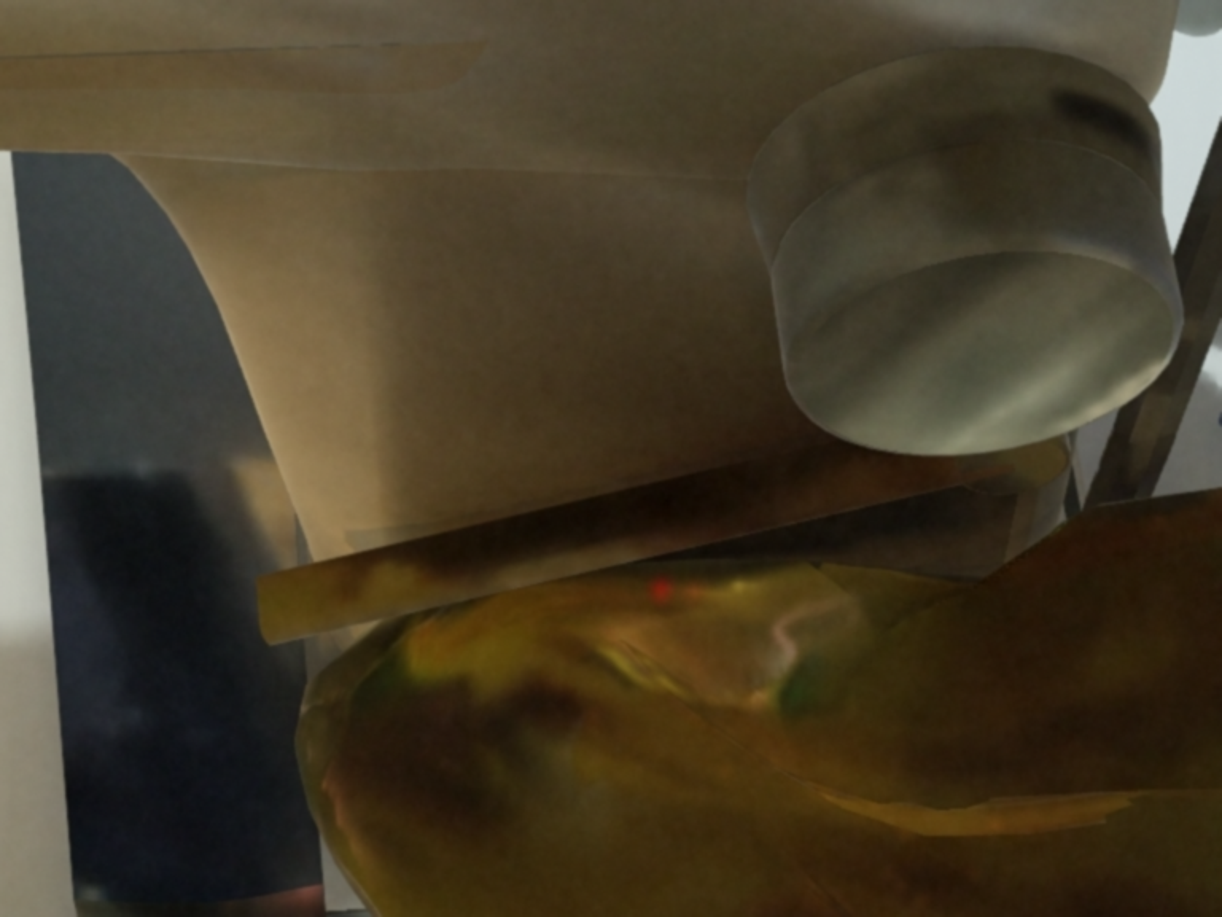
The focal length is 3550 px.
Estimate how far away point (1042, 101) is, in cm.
42.6
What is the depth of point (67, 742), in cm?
53.3
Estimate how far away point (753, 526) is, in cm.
48.7
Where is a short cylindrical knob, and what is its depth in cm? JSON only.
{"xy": [1046, 250], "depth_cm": 41.7}
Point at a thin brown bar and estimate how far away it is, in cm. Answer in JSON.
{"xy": [451, 561], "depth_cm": 49.4}
